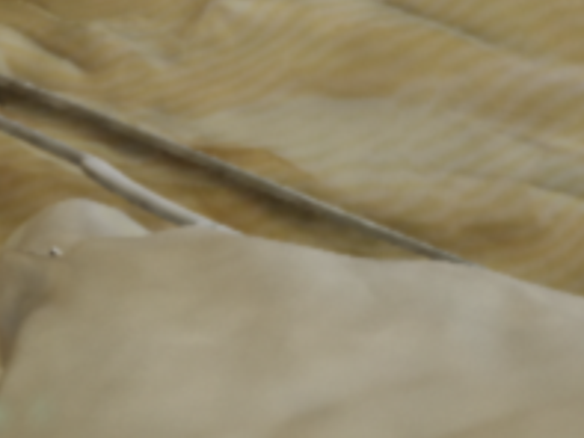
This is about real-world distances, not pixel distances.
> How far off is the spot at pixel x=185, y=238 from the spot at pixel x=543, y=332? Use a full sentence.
Measured in 3D, the distance from the spot at pixel x=543, y=332 to the spot at pixel x=185, y=238 is 12.5 centimeters.
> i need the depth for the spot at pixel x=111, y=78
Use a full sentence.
The range from the camera to the spot at pixel x=111, y=78 is 103.7 centimeters.
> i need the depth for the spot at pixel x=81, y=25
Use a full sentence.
In this image, the depth of the spot at pixel x=81, y=25 is roughly 105.8 centimeters.
